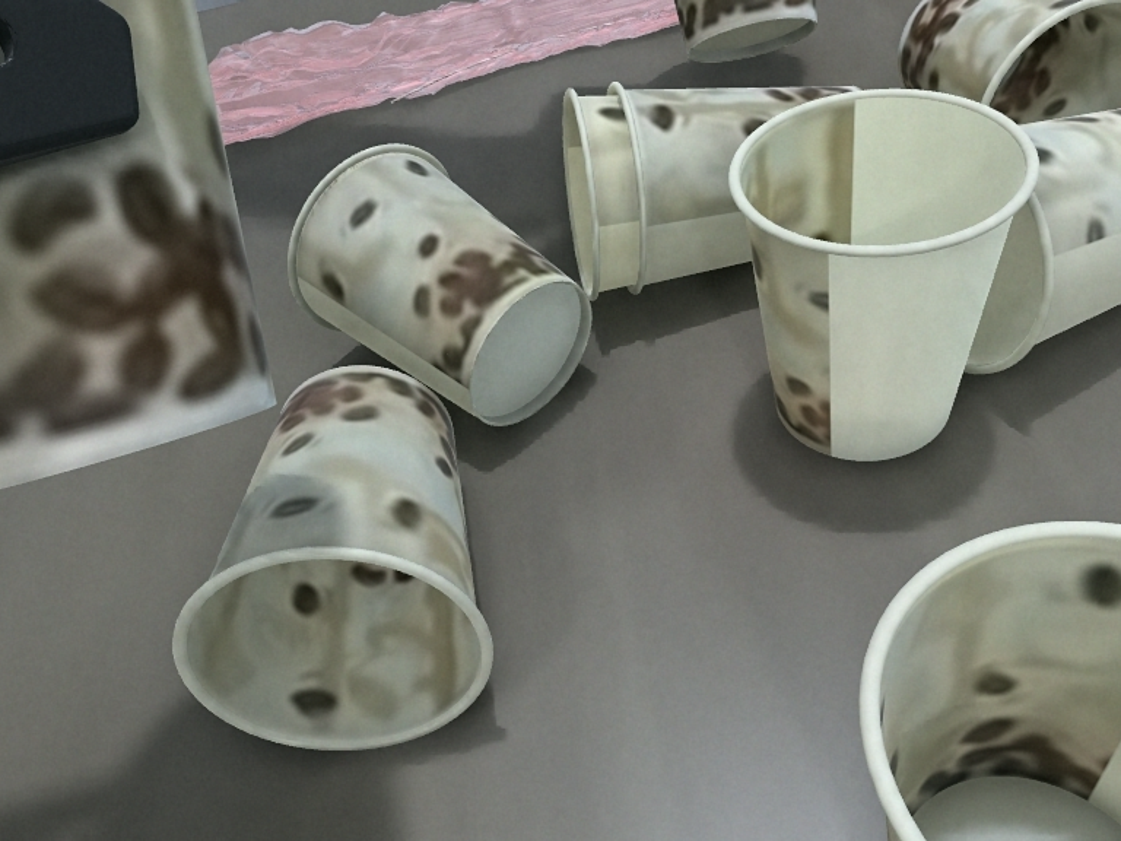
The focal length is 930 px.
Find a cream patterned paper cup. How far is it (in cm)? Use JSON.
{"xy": [399, 218], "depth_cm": 31.6}
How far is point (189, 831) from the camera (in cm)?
25.1
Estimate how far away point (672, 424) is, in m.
0.320
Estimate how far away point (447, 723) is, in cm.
25.9
